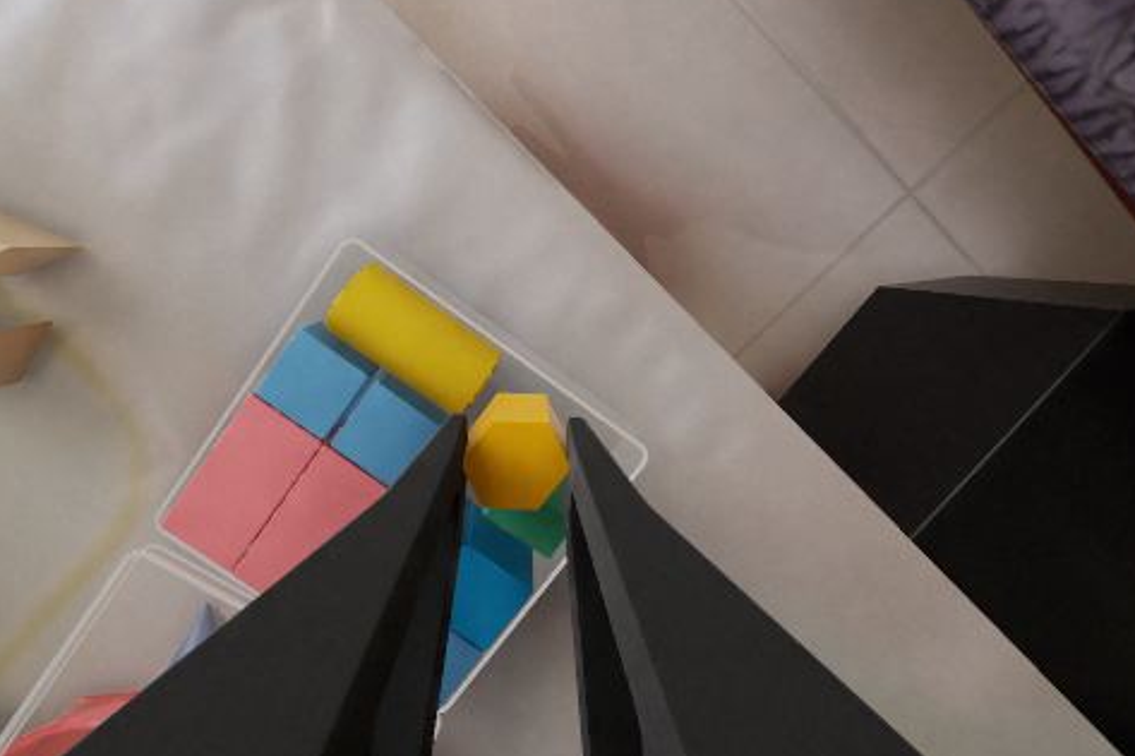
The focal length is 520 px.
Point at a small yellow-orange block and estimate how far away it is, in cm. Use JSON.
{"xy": [514, 462], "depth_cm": 10.1}
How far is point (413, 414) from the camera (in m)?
0.117
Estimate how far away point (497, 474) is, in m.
0.101
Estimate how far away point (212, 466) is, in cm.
11.9
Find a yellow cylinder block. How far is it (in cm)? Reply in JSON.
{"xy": [404, 318], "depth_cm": 11.6}
